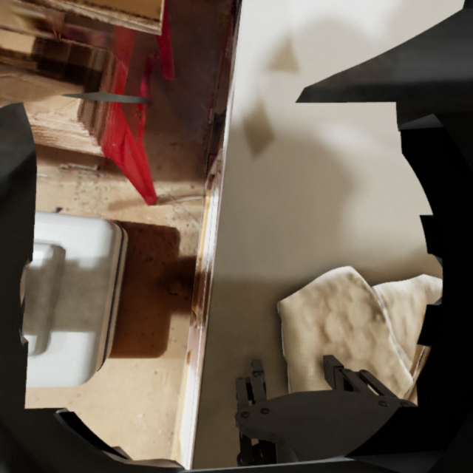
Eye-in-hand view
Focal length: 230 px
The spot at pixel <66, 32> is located 17.7 inches from the end effector's fingertips.
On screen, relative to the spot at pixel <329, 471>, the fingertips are higher.
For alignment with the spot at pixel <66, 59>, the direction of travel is left.
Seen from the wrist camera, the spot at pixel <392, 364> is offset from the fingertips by 3.4 inches to the right.
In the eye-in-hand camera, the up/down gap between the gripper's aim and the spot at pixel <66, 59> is 12.9 inches up.
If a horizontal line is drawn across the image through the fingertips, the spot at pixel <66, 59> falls above it.
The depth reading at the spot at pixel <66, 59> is 11.2 inches.
